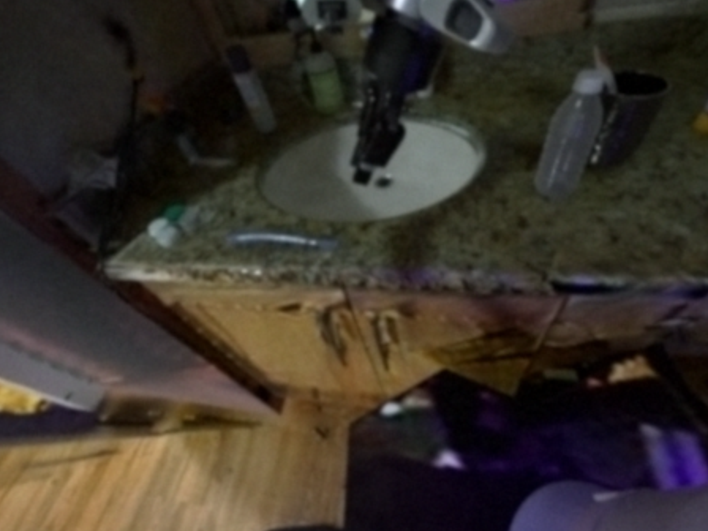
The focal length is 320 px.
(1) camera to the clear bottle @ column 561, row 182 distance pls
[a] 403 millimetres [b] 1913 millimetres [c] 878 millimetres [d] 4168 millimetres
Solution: a
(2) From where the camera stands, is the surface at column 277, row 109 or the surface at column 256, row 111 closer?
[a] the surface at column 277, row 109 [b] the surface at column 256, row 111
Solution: b
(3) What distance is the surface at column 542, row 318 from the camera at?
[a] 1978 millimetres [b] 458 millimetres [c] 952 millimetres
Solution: b
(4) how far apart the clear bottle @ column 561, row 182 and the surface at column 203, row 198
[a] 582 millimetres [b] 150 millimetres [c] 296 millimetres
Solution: a
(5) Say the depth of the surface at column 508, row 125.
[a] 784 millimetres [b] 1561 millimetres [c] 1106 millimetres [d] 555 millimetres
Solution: d
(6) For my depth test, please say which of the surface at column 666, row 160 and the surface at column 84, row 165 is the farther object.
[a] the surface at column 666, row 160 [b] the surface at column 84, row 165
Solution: b
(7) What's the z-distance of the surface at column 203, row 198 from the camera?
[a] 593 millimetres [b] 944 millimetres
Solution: a
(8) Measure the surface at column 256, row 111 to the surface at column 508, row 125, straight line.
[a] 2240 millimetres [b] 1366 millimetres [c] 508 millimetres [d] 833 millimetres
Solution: c
